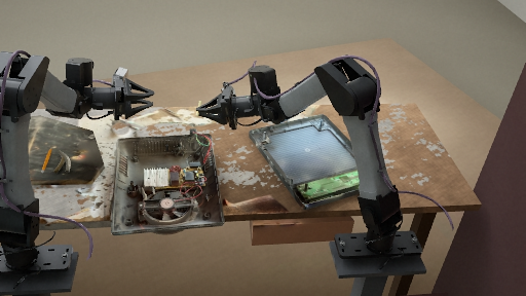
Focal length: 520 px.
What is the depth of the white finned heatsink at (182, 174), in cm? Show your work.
Physical size ≈ 15.8 cm
Endpoints: (144, 177), (204, 173)
Apparent size = √((204 − 144)² + (177 − 173)²) = 60 px
Distance = focal length × physical size / apparent size = 520 × 15.8 / 60 = 136.9 cm
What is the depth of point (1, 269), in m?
1.097
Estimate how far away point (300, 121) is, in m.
1.664
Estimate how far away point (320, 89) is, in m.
1.139
